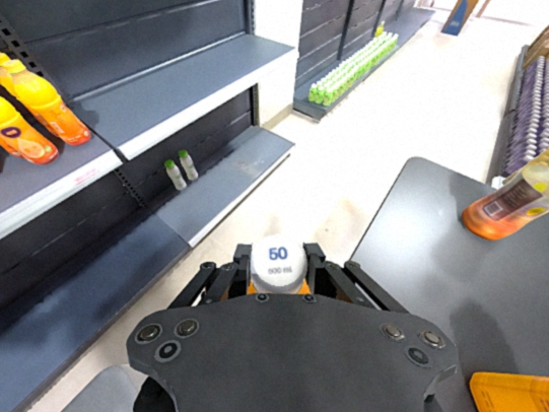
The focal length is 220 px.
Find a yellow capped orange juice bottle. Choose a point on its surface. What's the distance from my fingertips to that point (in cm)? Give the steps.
Where the fingertips would meet: pixel (277, 255), depth: about 13.3 cm
Yellow capped orange juice bottle: pixel (52, 106), depth: about 50.7 cm
Forward = object depth - fingertip depth = 50.7 - 13.3 = 37.4 cm
Right of the fingertips: about -50.7 cm
Down from the fingertips: about -22.8 cm
Total distance = sqrt(forward^2 + right^2 + down^2) = sqrt(37.4^2 + (-50.7)^2 + (-22.8)^2) = 67.0 cm
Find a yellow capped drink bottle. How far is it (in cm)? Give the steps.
Location: (523, 199)
Edges: (522, 168), (543, 214)
Size in pixels = sqrt((543 - 522)^2 + (214 - 168)^2) = 51 px
Physical size: about 7.1 cm
Distance from the camera = focal length * physical size / size in pixels = 220 * 7.1 / 51 = 30.6 cm
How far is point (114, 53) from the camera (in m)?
0.727
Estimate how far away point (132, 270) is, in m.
0.961
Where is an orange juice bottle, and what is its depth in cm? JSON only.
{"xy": [508, 410], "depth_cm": 21.4}
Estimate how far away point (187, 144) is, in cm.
117.6
